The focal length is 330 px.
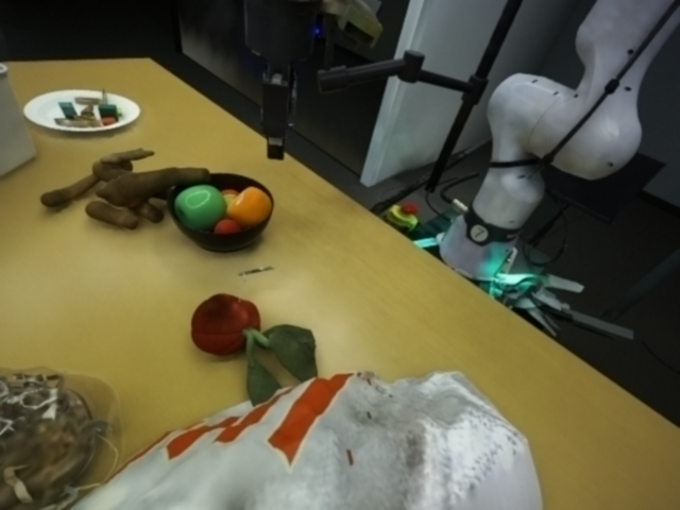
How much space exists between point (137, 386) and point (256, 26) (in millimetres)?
419

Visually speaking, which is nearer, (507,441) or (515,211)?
(507,441)

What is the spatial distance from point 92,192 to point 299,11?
51.3cm

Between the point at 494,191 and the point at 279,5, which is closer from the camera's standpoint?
the point at 279,5

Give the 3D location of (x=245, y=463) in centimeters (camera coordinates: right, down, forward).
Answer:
(-7.6, 16.8, 26.4)

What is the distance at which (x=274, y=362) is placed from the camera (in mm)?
438

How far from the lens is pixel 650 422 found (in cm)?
48.8

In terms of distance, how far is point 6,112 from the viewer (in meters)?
0.564

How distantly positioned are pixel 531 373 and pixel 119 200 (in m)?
0.702

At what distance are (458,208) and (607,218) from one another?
0.697 metres

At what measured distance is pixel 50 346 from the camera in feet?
1.300

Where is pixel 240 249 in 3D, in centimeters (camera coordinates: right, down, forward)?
(-17.2, -1.0, 56.6)

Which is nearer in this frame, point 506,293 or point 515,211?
point 515,211

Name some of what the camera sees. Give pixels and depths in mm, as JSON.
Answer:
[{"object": "white round dish", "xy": [48, 109], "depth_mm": 764}, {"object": "orange fruit", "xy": [253, 213], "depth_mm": 522}]

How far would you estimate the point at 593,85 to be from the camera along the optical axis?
18.82 inches

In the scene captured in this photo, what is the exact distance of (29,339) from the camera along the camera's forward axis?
397 millimetres

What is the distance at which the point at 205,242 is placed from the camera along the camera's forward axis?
51.4 cm

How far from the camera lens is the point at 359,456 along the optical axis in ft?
0.961
